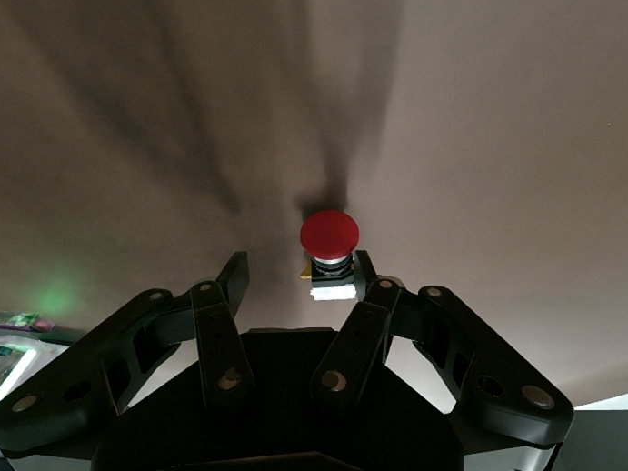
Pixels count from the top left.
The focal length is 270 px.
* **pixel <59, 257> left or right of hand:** left
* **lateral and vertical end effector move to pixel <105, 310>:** left 0.23m, down 0.11m
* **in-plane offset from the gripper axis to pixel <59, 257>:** left 0.21m, down 0.02m
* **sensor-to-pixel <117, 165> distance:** 0.16m
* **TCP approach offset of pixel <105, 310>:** 0.10m
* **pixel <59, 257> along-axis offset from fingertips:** 0.06m
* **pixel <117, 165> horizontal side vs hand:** left
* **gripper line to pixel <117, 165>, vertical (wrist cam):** up 0.06m
